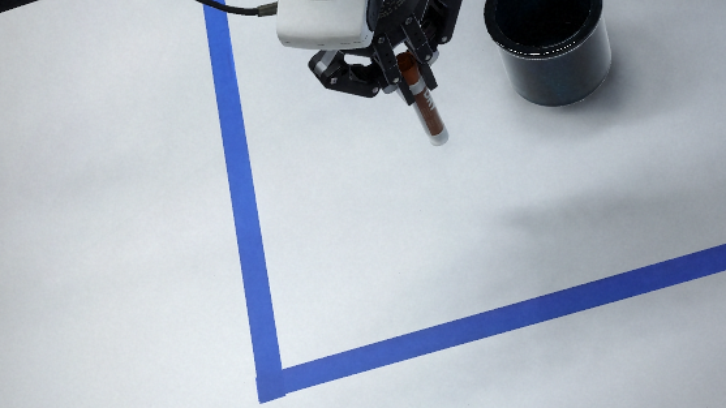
How far from the marker seen at (435, 129) is the dark mug seen at (557, 58)?
Answer:
Around 0.13 meters, point to point.
How far is the spot at pixel (306, 146) located from the spot at pixel (41, 68)?
Answer:
My estimate is 0.32 meters.
the depth at the spot at pixel (306, 146)?
Answer:
Depth: 1.45 meters.
Next, the distance between the spot at pixel (291, 403) and the spot at pixel (602, 138).
Answer:
About 0.36 meters.
Tell me the distance from the viewpoint to the dark mug seen at (557, 58).
Answer:
About 1.32 meters from the camera.
